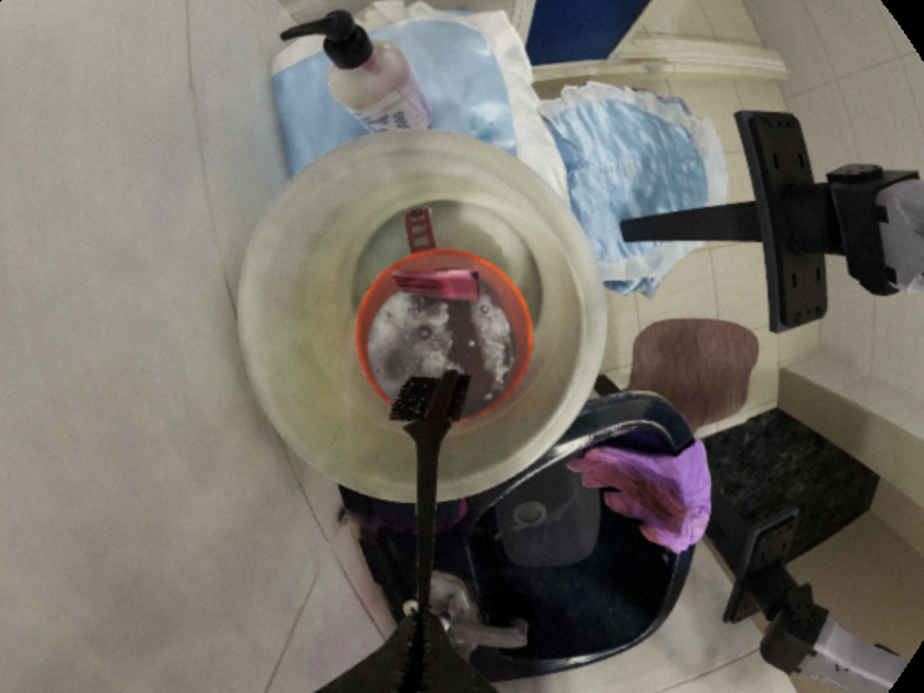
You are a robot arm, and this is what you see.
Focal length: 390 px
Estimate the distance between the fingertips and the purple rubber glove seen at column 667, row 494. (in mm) 376 mm.
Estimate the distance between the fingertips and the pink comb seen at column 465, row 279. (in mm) 203 mm.
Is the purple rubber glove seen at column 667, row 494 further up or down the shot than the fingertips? Up.
